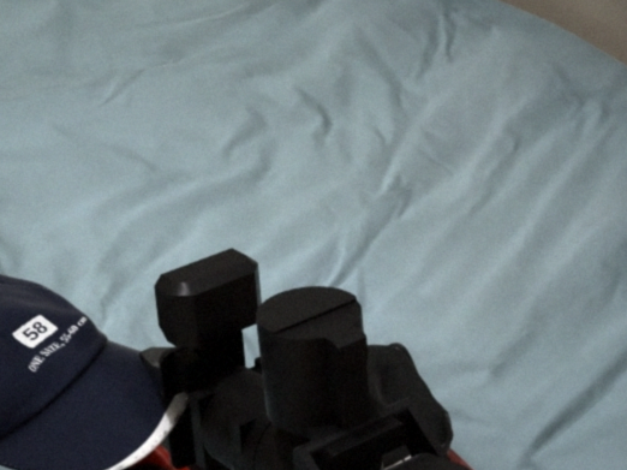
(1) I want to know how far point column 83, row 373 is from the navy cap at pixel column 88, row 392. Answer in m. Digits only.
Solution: 0.02
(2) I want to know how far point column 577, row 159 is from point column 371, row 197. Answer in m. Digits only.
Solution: 0.22
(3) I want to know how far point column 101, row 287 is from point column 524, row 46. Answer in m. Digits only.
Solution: 0.62
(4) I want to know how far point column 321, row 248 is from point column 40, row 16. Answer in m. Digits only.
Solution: 0.50
